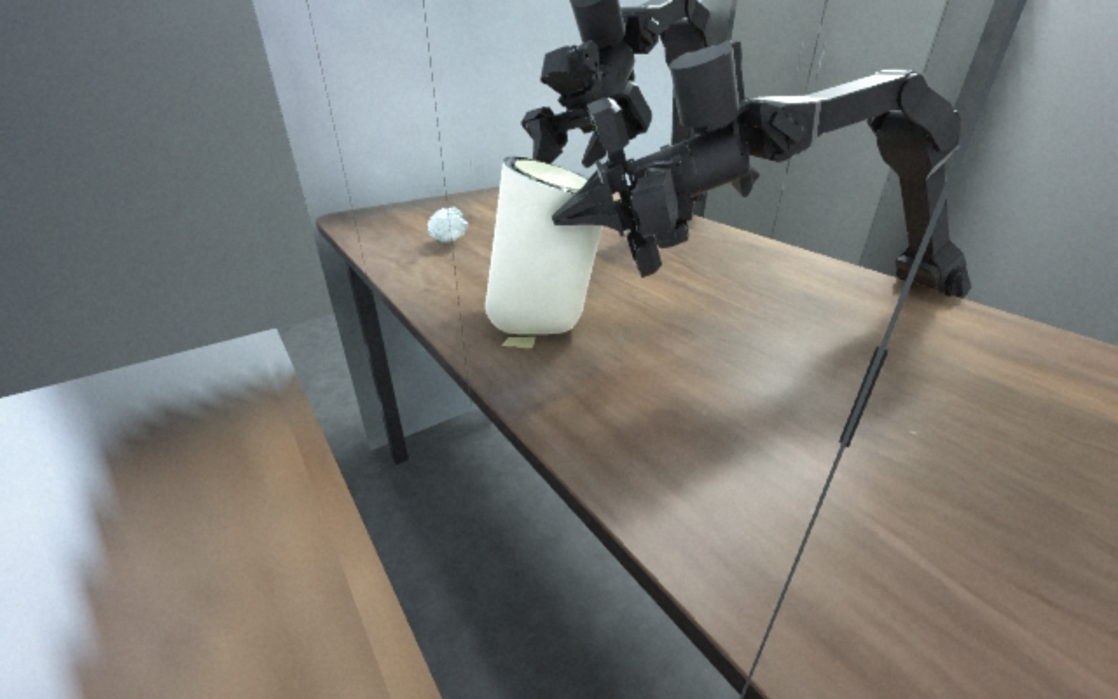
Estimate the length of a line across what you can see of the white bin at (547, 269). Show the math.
True span ≈ 21.2 cm
Edges: (535, 333), (556, 166)
Apparent span = √((556 - 535)² + (333 - 166)²) = 168 px
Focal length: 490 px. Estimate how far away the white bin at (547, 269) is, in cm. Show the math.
Depth = focal length · true span / apparent span = 490 · 21.2 / 168 = 61.8 cm
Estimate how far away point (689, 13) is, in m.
0.800
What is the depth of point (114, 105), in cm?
161.4
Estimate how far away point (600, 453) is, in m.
0.473
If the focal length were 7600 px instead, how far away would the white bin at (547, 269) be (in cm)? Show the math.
Depth = focal length · true span / apparent span = 7600 · 21.2 / 168 = 959.0 cm
